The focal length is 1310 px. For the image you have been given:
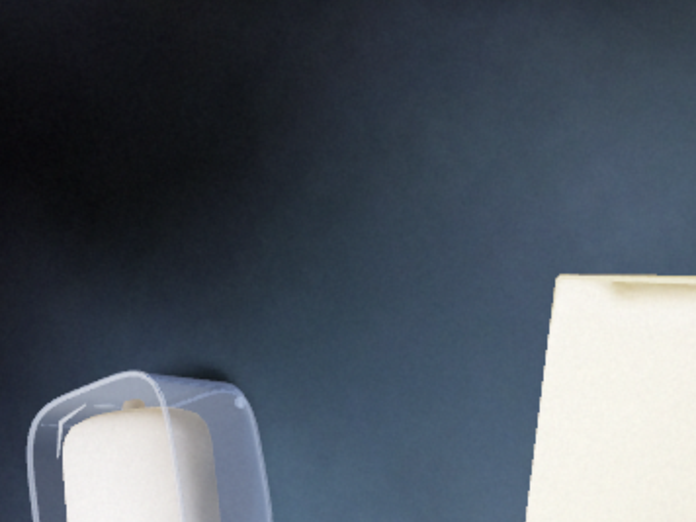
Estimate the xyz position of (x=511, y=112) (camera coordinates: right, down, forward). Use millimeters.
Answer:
(32, -30, 262)

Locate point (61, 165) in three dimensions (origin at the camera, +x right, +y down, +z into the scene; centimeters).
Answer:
(-7.6, -2.6, 34.6)

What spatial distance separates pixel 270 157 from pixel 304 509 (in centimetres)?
8.0

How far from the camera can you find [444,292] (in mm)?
266

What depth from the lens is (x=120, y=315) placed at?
1.067 feet

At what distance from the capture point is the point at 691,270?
0.23 meters

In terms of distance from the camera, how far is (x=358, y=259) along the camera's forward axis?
0.921 feet

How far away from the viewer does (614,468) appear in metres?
0.17

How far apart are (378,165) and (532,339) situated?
0.05 m

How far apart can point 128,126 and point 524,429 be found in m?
0.14

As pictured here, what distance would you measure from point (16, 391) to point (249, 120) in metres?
0.10

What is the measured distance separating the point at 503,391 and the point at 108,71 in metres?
0.15

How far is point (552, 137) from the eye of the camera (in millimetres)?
255

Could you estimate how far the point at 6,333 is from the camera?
35.3cm

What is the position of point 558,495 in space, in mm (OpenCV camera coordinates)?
(27, 31, 171)

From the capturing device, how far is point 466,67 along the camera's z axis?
26.9 cm

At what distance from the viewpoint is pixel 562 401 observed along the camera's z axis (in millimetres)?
172

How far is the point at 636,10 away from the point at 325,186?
0.257ft
